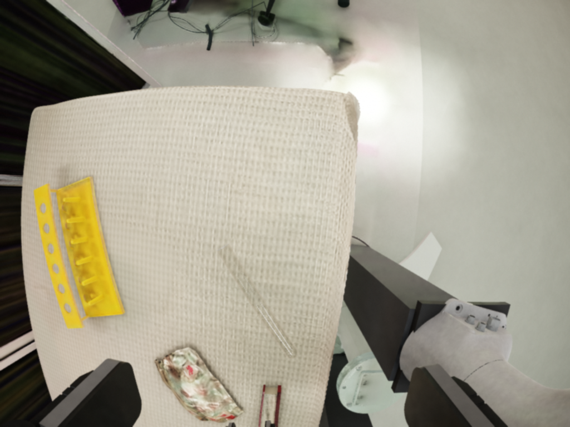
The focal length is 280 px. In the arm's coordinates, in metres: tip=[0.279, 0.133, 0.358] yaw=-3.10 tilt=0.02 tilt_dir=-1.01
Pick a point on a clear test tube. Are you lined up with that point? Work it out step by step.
Clear test tube: at (230, 262)
Where the gripper would land: (283, 241)
Gap right in the picture: about -0.072 m
Gap up in the picture: about -0.027 m
Picture right, in the arm's axes = (cos(yaw), sin(yaw)) = (cos(-3.10), sin(-3.10)) = (-0.999, -0.042)
Picture up, in the arm's axes = (-sin(yaw), cos(yaw)) = (0.042, -0.999)
Move = gap right * picture right + gap up * picture up = -0.072 * (-0.999, -0.042) + (-0.027) * (0.042, -0.999) = (0.071, 0.030) m
New position = tip + move = (0.279, 0.133) + (0.071, 0.030) = (0.350, 0.163) m
Length of the move = sqrt(0.071^2 + 0.030^2) = 0.077 m
Lined up (within 0.02 m)? 0.077 >= 0.02, so no
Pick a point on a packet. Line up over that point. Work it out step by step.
Packet: at (200, 398)
Where the gripper would land: (283, 241)
Gap right in the picture: about -0.138 m
Gap up in the picture: about -0.263 m
Picture right, in the arm's axes = (cos(yaw), sin(yaw)) = (cos(-3.10), sin(-3.10)) = (-0.999, -0.042)
Picture up, in the arm's axes = (-sin(yaw), cos(yaw)) = (0.042, -0.999)
Move = gap right * picture right + gap up * picture up = -0.138 * (-0.999, -0.042) + (-0.263) * (0.042, -0.999) = (0.127, 0.269) m
New position = tip + move = (0.279, 0.133) + (0.127, 0.269) = (0.406, 0.402) m
Length of the move = sqrt(0.127^2 + 0.269^2) = 0.297 m
Lined up already (within 0.02 m)? 0.297 >= 0.02, so no
